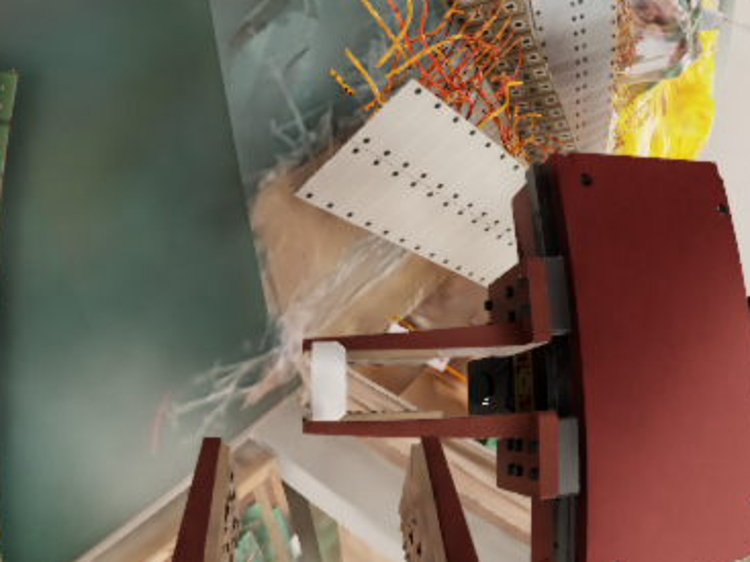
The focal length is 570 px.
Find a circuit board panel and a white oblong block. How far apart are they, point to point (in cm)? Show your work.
Circuit board panel: pixel (462, 246), depth: about 37.0 cm
White oblong block: pixel (334, 368), depth: about 12.9 cm
Offset across the image: about 10.2 cm
Depth offset = 37.0 - 12.9 = 24.1 cm
Distance = sqrt(offset across the image^2 + depth offset^2) = sqrt(10.2^2 + 24.1^2) = 26.2 cm
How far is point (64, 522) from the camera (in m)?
0.268
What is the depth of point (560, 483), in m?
0.140
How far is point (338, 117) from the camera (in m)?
0.324
